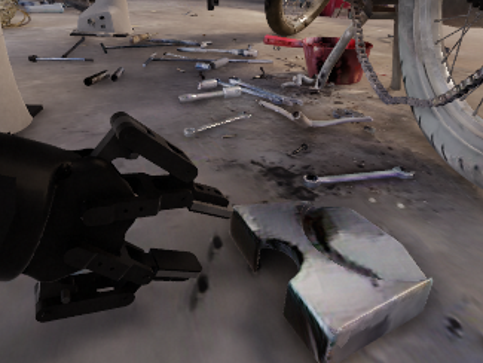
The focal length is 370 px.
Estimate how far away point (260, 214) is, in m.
0.349
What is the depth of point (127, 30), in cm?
142.0
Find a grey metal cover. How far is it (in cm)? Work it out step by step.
Pixel: (351, 262)
Endpoints: (293, 200), (383, 336)
Span in pixels = sqrt((383 - 293)**2 + (336 - 200)**2) = 163 px
Actual span ~ 13.6 cm
Depth = focal length * actual span / span in pixels = 370 * 13.6 / 163 = 30.9 cm
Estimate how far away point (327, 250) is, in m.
0.317
